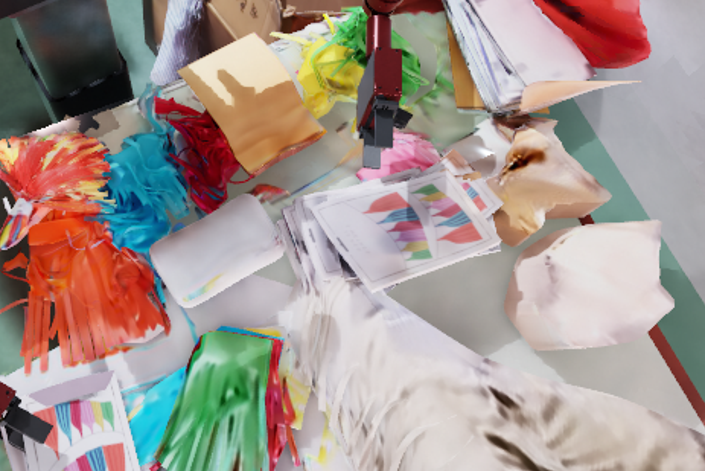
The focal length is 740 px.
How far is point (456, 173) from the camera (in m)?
1.325
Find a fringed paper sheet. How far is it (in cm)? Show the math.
Location: (230, 419)
Edge pixels: (173, 408), (264, 424)
Size in the image = sqrt((264 - 173)**2 + (424 - 408)**2) = 92 px
Real size ~ 14.8 cm
Depth = focal length * real size / size in the image = 740 * 14.8 / 92 = 119.0 cm
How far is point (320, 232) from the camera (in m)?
1.249
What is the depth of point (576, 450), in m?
1.186
